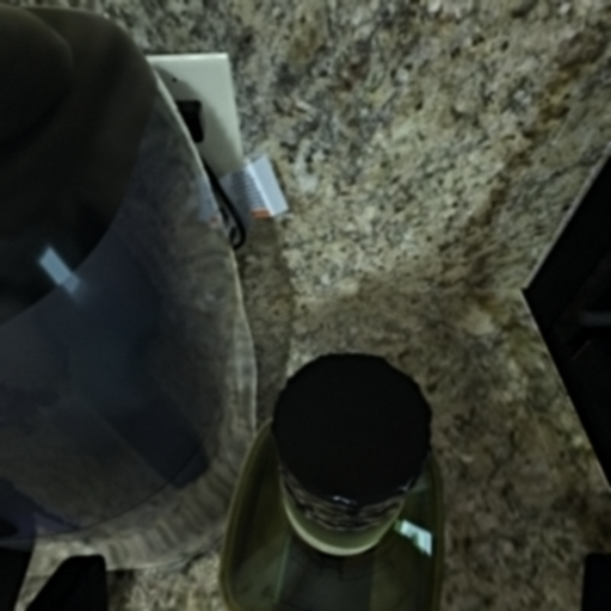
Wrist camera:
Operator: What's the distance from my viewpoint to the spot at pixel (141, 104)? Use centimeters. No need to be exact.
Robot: 18 cm
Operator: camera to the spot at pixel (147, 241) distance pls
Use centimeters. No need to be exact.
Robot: 16 cm
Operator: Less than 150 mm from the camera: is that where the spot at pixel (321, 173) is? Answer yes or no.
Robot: no
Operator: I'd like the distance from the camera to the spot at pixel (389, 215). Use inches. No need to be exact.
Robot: 15 in
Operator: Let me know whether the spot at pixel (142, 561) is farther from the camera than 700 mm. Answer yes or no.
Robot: no
